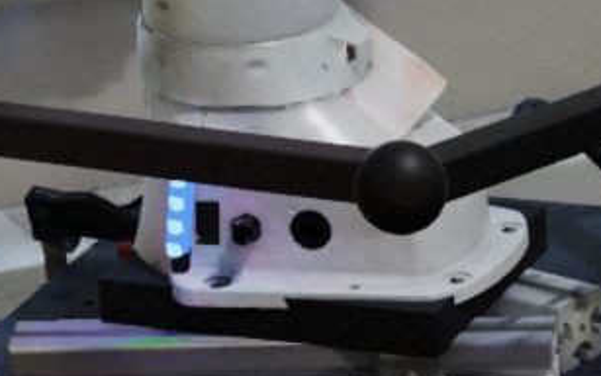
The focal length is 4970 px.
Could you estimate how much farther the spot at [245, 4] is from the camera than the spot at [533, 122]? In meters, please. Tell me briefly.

Around 0.62 meters, I think.

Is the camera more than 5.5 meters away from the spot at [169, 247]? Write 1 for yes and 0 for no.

0

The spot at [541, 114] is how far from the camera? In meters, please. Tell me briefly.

2.12 meters from the camera.

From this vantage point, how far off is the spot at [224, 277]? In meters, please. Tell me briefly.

About 2.76 meters.

